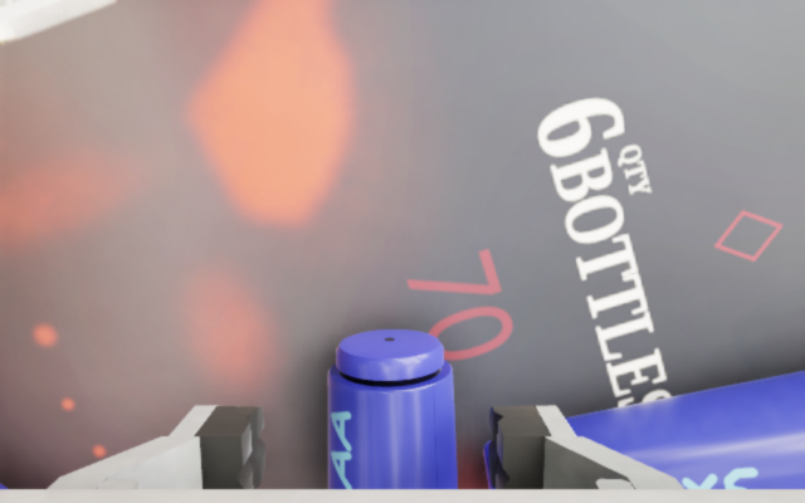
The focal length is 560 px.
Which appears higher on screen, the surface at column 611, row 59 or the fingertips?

the surface at column 611, row 59

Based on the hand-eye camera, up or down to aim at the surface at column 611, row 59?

up

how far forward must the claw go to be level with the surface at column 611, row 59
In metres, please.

0.034

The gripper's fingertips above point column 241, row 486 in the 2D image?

yes

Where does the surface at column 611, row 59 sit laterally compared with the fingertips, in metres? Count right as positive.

0.062

